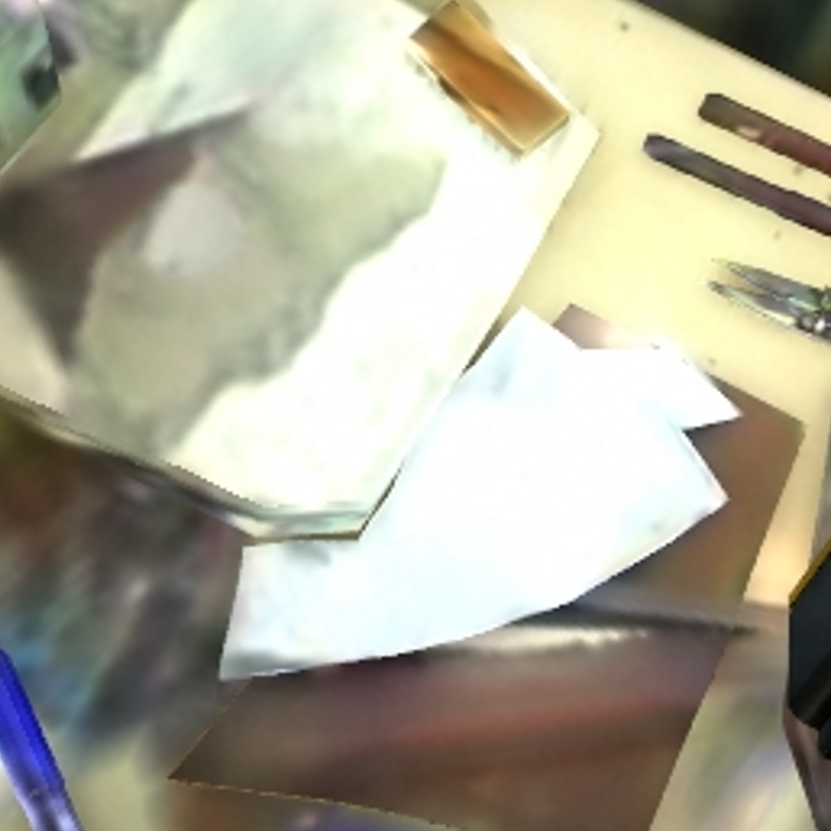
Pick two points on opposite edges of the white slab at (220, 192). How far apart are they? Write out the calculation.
Real span ≈ 16.5 cm
Edge pixels: (51, 113), (494, 321)
Span in pixels = √((494 - 51)² + (321 - 113)²) = 489 px
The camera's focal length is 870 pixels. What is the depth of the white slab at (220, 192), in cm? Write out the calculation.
Distance from the camera = focal length × real span / span in pixels = 870 × 16.5 / 489 = 29.4 cm
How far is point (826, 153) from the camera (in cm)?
39.0
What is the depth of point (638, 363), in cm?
31.6
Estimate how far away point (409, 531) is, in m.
0.264
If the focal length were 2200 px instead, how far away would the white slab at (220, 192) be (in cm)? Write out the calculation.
Distance from the camera = focal length × real span / span in pixels = 2200 × 16.5 / 489 = 74.2 cm
